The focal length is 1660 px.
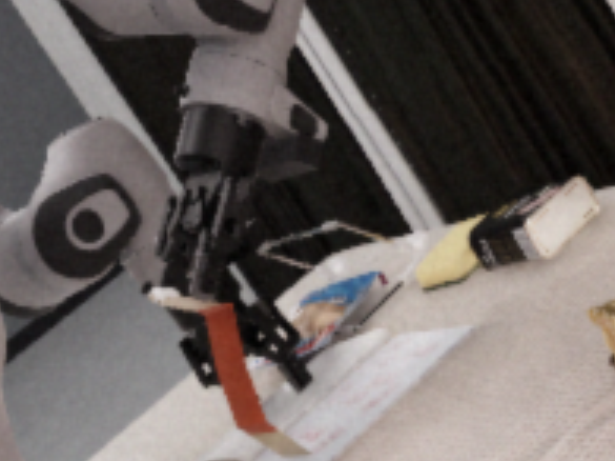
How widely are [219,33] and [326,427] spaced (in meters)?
0.36

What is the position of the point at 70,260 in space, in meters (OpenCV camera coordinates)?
(-0.218, 0.028, 1.528)

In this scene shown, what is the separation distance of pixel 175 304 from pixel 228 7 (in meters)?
0.26

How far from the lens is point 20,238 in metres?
1.55

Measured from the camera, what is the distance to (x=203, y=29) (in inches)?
56.09

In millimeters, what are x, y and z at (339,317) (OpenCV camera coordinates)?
(33, 91, 1737)

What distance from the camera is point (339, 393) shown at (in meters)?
1.56

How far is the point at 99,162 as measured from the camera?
1.58m

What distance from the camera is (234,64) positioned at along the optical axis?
1.45 m

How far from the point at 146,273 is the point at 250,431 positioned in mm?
223

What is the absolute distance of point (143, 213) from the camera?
159.2cm

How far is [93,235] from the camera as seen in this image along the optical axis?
1.54m

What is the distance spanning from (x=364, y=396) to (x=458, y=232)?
277 mm

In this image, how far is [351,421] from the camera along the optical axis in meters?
1.47
